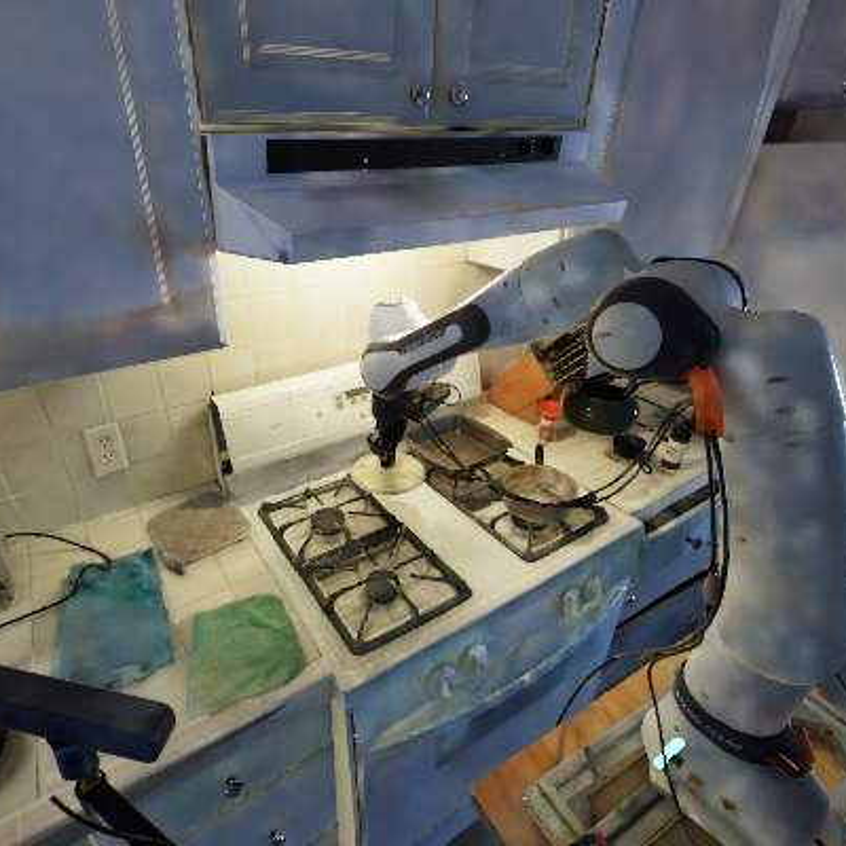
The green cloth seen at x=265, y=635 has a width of 17.5 cm.
